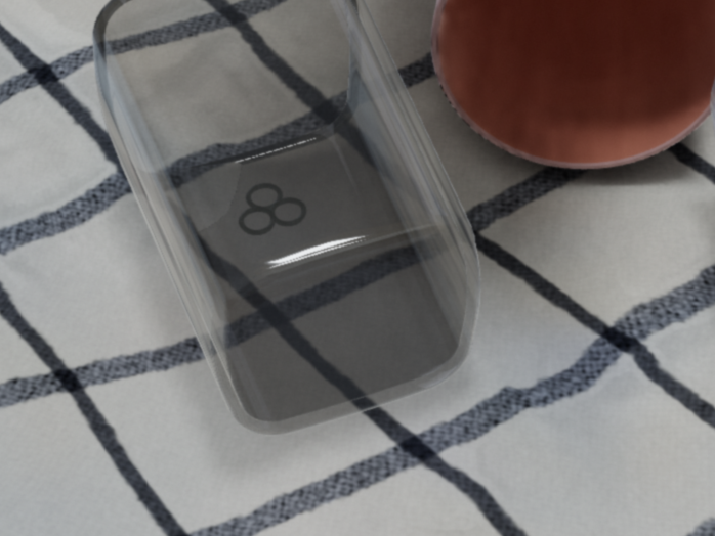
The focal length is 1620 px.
> Say how far the grey clear square cup @ [261, 238] is from the point at [69, 110]. A rough figure will do. Don't use digits.
thirteen centimetres
> the grey clear square cup @ [261, 238] vs the point at [46, 164], which is further away
the point at [46, 164]
> Can you tell if the point at [96, 455] is closer to the camera than the point at [598, 175]?
yes
